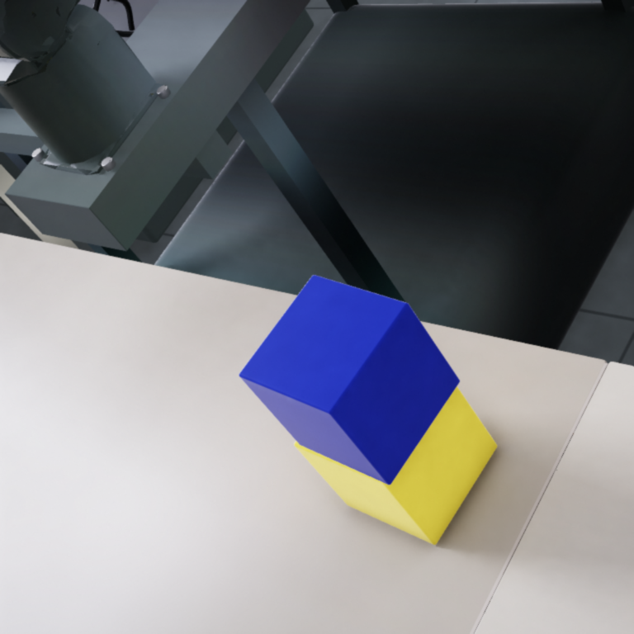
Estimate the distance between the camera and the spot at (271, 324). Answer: approximately 28.7 inches
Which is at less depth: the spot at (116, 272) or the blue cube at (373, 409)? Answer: the blue cube at (373, 409)
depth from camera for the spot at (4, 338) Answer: approximately 33.7 inches
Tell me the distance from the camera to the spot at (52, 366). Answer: approximately 31.8 inches
